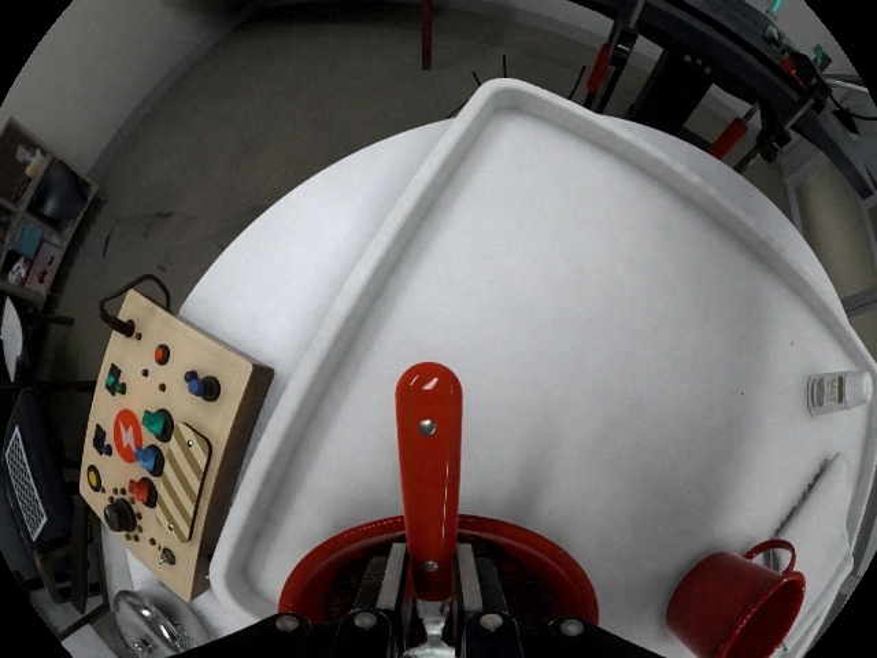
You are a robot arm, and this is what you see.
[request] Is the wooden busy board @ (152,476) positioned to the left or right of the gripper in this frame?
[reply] Left.
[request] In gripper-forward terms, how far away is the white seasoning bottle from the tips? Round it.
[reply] ~7 centimetres.
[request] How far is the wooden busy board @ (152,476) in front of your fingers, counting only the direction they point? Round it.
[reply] ~6 centimetres.
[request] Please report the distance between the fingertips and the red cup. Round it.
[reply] ~21 centimetres.
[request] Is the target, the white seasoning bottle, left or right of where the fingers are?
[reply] Right.
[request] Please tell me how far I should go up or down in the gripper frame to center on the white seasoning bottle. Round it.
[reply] 3 centimetres up.
